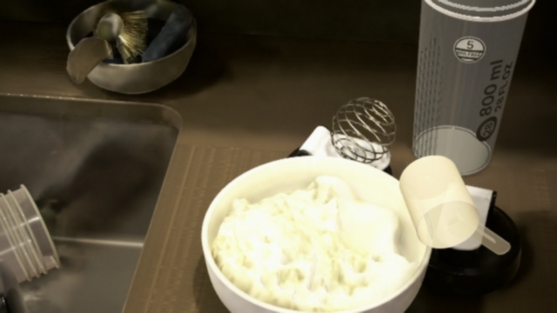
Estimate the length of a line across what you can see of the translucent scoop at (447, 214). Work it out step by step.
Actual span ≈ 4.7 cm
Opposite edges: (417, 236), (471, 198)
Span in pixels = √((471 − 417)² + (236 − 198)²) = 66 px
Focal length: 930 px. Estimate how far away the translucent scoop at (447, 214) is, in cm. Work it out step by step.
Distance = focal length × actual span ÷ span in pixels = 930 × 4.7 ÷ 66 = 66.2 cm
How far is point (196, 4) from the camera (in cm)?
98.2
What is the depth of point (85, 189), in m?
0.979
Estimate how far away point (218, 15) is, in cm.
98.7
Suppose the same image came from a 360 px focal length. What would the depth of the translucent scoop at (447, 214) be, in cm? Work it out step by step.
Distance = focal length × actual span ÷ span in pixels = 360 × 4.7 ÷ 66 = 25.6 cm
